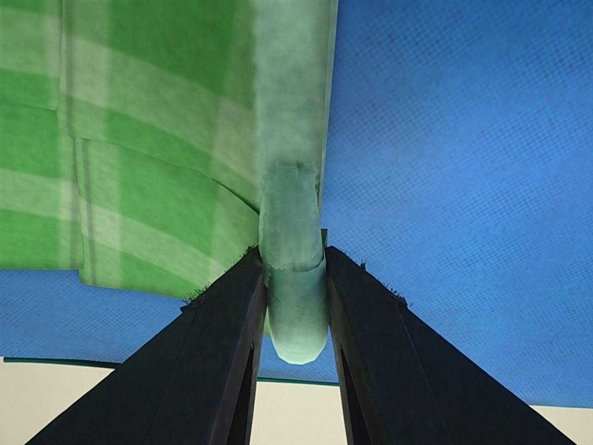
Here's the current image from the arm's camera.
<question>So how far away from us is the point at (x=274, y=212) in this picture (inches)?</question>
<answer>Somewhere near 5.2 inches.</answer>
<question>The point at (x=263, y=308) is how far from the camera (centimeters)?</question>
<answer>The camera is 14.0 centimeters from the point at (x=263, y=308).</answer>
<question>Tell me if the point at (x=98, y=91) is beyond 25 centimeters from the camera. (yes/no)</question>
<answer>No.</answer>
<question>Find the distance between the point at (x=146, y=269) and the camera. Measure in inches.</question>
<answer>It's about 7.0 inches away.</answer>
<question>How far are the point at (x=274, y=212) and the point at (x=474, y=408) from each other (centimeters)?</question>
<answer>Close to 6.0 centimeters.</answer>
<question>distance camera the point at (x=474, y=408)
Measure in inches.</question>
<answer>I'd estimate 3.4 inches.</answer>
